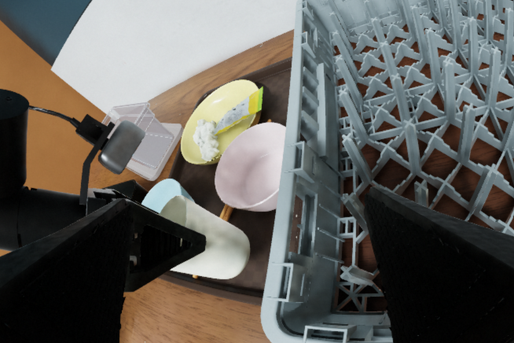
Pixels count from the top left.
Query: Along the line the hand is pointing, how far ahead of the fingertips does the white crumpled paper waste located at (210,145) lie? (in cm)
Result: 32.0 cm
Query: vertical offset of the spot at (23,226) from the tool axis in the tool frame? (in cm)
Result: down 4.9 cm
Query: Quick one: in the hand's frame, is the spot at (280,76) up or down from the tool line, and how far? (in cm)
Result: down 4.9 cm
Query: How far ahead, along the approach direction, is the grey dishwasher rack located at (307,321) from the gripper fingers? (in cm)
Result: 0.5 cm
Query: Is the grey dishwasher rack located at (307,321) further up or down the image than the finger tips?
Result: down
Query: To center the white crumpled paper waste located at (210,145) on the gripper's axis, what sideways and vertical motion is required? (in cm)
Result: left 5.6 cm, down 14.9 cm
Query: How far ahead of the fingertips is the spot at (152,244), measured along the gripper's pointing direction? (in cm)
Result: 5.4 cm
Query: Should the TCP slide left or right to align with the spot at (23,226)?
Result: left
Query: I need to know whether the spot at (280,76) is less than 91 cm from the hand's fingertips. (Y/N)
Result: Y
